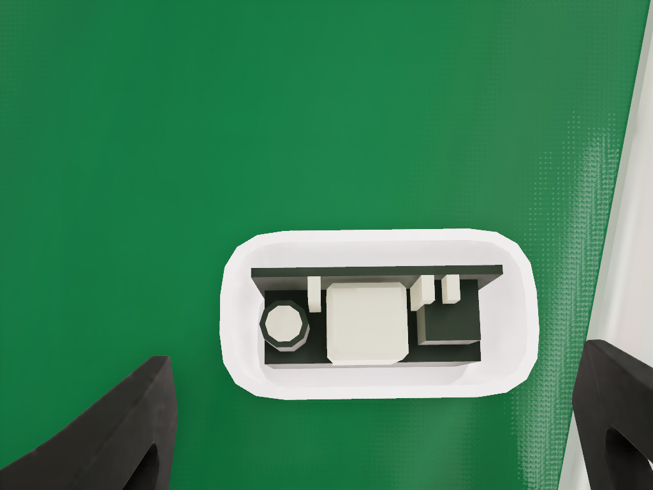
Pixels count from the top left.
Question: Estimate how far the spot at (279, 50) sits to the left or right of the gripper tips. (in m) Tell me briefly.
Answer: My estimate is 0.019 m left.

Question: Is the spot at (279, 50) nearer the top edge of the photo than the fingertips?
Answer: Yes.

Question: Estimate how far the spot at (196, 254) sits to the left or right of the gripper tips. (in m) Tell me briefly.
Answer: My estimate is 0.037 m left.

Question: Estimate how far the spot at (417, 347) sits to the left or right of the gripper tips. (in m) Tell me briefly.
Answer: My estimate is 0.008 m right.

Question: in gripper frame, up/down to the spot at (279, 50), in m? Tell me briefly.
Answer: I'd say 0.034 m up.

